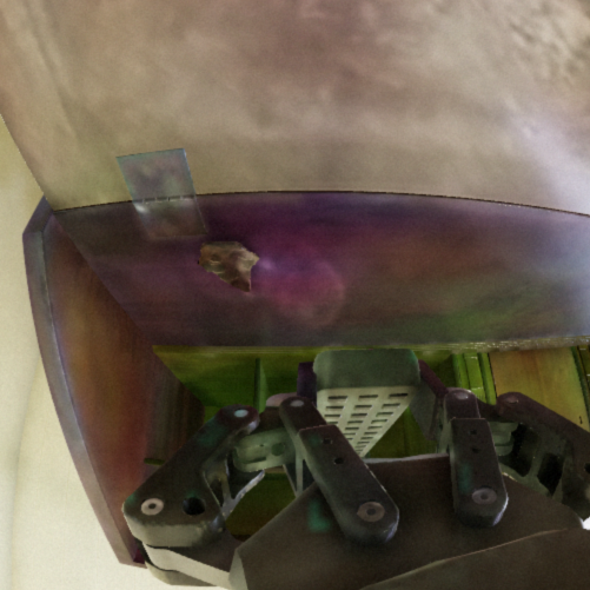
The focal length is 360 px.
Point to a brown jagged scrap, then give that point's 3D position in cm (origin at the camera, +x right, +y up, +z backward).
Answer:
(239,266), at (-4.0, 2.0, -25.5)

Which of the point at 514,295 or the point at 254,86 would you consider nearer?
the point at 254,86

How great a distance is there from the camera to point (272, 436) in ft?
0.361

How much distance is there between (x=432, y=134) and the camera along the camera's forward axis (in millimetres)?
166

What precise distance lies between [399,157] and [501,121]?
0.201 feet

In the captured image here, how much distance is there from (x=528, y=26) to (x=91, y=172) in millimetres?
245

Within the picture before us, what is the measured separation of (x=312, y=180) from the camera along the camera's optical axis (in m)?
0.195

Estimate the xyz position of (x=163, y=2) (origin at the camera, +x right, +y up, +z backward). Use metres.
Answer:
(-0.055, 0.123, -0.108)

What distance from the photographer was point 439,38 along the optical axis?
0.122 metres

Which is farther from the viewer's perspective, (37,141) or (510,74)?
(37,141)

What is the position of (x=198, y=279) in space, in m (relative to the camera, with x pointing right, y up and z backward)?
(-0.077, 0.012, -0.279)

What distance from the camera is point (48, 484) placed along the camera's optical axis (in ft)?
1.794

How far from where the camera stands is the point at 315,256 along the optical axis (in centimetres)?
25.4

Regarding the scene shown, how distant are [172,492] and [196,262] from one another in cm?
20.5

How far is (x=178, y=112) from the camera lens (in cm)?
15.6

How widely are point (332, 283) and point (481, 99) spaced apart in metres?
0.177

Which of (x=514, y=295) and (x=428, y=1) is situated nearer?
(x=428, y=1)

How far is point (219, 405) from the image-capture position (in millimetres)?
605
